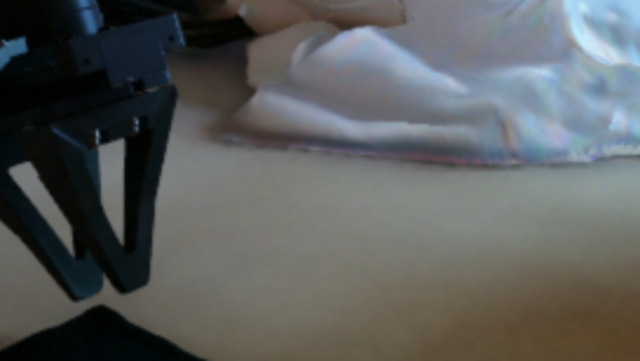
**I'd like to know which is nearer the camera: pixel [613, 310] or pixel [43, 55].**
Pixel [43, 55].

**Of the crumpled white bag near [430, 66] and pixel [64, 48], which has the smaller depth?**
Pixel [64, 48].

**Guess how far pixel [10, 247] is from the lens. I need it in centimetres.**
Around 66cm.

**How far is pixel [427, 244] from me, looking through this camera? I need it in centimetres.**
Around 69cm.

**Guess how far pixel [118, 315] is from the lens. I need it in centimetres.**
Around 58cm.

